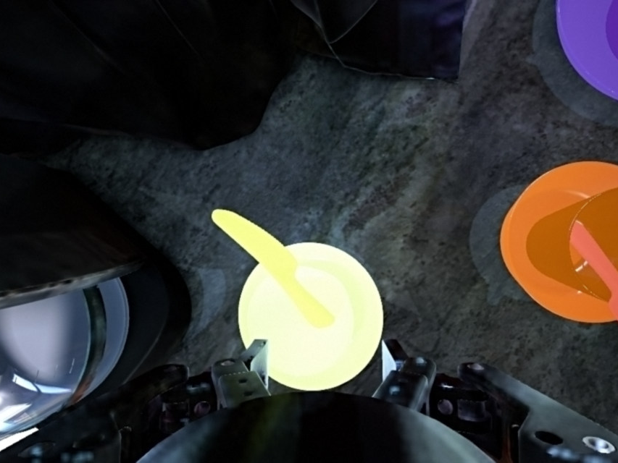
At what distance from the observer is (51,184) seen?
1.043 ft

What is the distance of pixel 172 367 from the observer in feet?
0.401

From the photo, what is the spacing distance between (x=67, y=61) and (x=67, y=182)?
0.369 ft

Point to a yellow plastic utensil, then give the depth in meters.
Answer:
(257, 236), 0.200 meters

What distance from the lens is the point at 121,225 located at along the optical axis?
34.4cm

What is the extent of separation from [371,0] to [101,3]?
212mm

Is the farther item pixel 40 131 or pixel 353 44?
pixel 40 131

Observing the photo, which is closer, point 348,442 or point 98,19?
point 348,442

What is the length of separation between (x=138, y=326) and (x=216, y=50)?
0.897 feet

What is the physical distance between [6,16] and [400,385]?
1.176ft

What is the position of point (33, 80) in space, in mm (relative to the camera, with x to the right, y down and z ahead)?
(-266, -147, 342)

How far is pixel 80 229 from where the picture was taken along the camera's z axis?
11.21 inches

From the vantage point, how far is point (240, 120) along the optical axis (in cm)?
32.0

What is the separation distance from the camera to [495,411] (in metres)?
0.113

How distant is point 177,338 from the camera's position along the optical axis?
0.336 metres

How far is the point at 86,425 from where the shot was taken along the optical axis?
8.5 centimetres

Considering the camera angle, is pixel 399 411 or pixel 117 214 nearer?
pixel 399 411

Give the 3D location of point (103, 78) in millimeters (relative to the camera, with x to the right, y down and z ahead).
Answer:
(-189, -142, 320)
